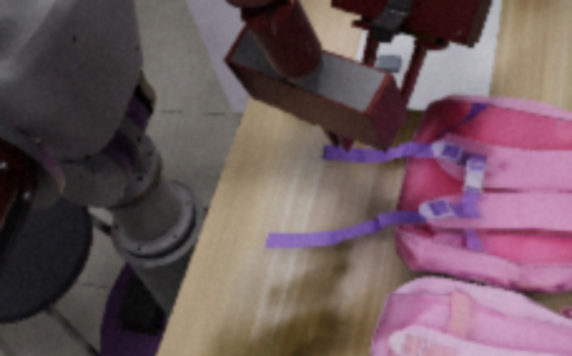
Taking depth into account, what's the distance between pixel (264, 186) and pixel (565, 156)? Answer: roughly 42.2 centimetres
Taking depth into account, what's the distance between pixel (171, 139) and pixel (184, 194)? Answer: roughly 105.6 centimetres
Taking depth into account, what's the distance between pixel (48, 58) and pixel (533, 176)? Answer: roughly 65.1 centimetres
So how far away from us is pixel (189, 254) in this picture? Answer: roughly 115.2 centimetres
